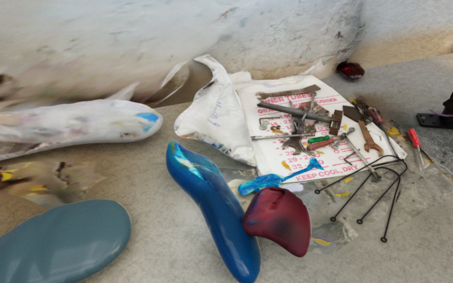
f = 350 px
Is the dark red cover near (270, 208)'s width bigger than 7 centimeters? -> yep
